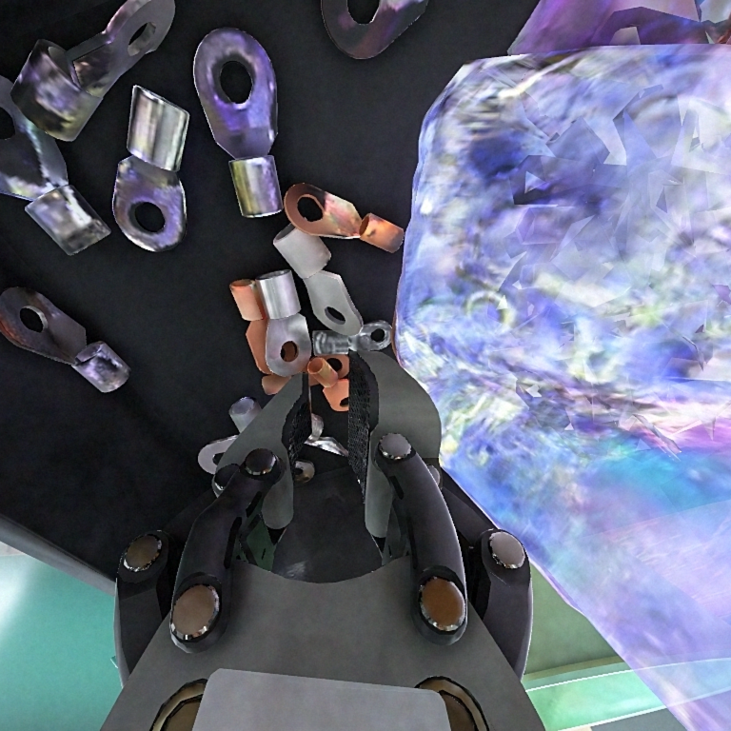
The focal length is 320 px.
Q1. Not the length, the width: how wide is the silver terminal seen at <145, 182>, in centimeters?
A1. Around 1.8 centimetres.

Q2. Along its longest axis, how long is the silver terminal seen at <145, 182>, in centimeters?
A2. Around 4.4 centimetres.

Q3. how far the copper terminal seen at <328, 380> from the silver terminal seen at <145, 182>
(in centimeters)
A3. Around 9.1 centimetres.

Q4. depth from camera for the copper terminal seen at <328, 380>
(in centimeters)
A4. Around 13.8 centimetres.

